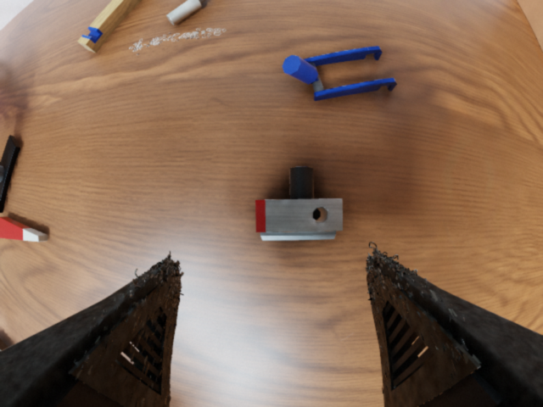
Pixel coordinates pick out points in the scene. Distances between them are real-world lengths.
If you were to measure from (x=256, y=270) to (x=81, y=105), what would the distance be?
22.9 centimetres

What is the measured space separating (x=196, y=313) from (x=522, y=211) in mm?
314

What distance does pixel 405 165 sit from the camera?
14.9 cm

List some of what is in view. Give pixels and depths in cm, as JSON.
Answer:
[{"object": "wedge", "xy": [9, 231], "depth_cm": 15.7}, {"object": "block", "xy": [279, 219], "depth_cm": 12.9}, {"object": "bar", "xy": [110, 21], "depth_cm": 15.5}, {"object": "blue two-pronged bracket", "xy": [291, 66], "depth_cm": 12.7}, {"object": "pin", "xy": [192, 5], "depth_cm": 15.1}]

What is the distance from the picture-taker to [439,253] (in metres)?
0.146

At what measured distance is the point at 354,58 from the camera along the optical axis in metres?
0.147

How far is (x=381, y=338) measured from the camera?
0.066 meters

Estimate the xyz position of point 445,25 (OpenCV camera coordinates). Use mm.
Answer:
(181, -185, 148)

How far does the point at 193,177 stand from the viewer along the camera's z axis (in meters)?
0.157

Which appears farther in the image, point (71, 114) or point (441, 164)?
point (71, 114)

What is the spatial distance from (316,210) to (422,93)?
0.131 metres

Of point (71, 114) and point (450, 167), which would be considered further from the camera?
point (71, 114)

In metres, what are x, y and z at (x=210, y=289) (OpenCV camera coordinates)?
(-0.043, 0.061, 0.155)

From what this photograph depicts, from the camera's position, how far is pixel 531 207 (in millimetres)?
138

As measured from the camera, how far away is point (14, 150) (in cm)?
16.3

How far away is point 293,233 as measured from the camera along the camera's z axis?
0.137 m

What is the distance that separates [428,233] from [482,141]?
105 millimetres
